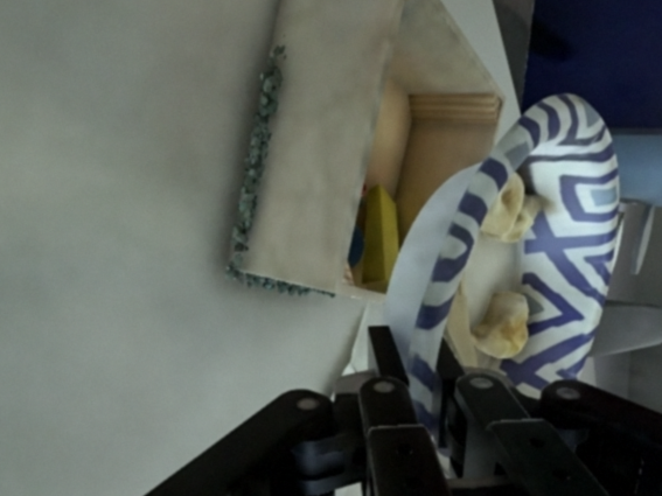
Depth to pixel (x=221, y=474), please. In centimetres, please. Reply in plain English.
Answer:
The depth is 9.3 centimetres.
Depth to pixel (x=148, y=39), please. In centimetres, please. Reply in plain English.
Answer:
The depth is 20.1 centimetres.
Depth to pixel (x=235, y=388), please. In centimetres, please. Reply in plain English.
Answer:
The depth is 26.0 centimetres.
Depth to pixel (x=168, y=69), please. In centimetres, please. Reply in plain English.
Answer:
The depth is 20.9 centimetres.
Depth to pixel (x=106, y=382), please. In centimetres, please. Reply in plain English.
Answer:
The depth is 20.1 centimetres.
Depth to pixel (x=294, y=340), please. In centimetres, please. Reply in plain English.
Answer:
The depth is 29.4 centimetres.
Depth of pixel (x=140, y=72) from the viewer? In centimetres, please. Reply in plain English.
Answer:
20.0 centimetres.
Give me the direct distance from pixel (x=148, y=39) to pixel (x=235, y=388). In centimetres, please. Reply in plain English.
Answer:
It's about 15.6 centimetres.
